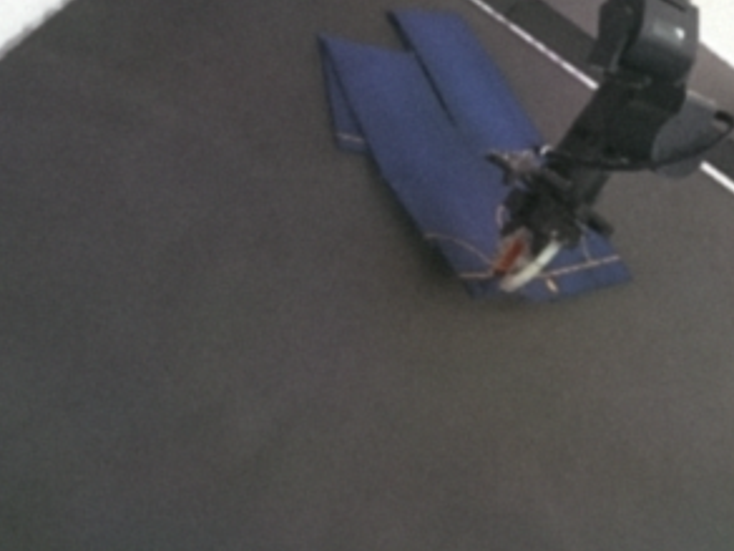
- Tell me the distance from the viewpoint to the surface at 154,363.
- about 65.7cm
- Camera-to-surface at 627,544 range?
- about 78.4cm
- If you stretched a string from the surface at 154,363 straight to the surface at 51,79, how long would it be?
- about 26.3cm
- In this photo, does the surface at 179,338 lie less than 50cm from the point the shot was taken from? Reply YES or NO.
- NO
- Tell which is farther away: the surface at 715,406 or the surface at 51,79.
- the surface at 715,406
- How far into the scene is the surface at 471,320, counting from the camera?
- about 83.8cm
- So how far away from us is the surface at 162,494 in this picture?
- about 61.0cm
